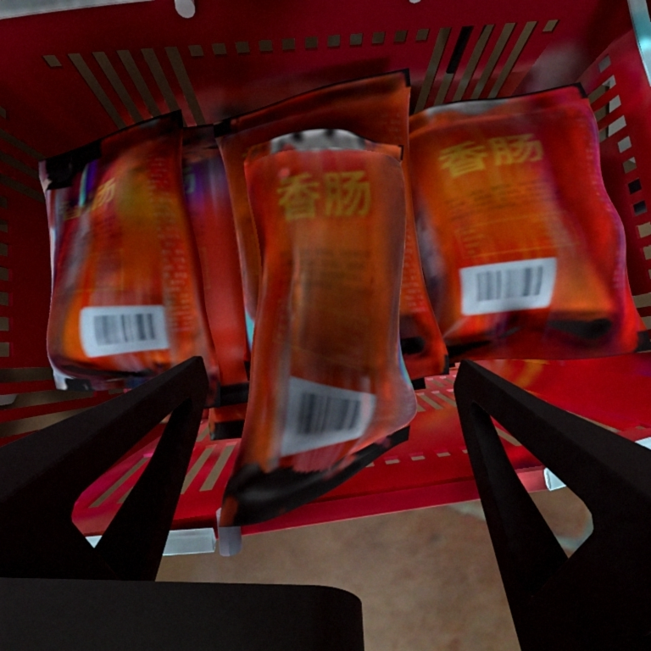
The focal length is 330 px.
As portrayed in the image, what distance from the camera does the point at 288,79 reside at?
211 mm

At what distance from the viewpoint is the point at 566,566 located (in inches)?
2.61

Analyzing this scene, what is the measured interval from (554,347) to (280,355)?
151mm

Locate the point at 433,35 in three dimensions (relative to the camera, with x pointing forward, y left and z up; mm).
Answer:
(197, -64, 171)

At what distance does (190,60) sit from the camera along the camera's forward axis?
0.635 ft

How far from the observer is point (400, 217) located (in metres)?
0.13

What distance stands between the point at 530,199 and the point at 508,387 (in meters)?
0.12

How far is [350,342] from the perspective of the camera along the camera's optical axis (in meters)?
0.12

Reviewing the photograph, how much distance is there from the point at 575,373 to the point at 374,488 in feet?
0.60

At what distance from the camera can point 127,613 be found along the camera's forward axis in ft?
0.12

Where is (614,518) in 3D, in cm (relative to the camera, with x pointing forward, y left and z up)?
(5.6, -4.8, -3.2)

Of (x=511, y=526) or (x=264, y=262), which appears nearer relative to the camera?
(x=511, y=526)

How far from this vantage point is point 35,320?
0.18 m

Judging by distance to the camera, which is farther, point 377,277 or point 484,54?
point 484,54

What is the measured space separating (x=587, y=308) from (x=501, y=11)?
6.82 inches

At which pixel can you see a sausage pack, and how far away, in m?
(306, 331), 0.121 m

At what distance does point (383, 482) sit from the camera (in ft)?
0.48

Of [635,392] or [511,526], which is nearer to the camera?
[511,526]
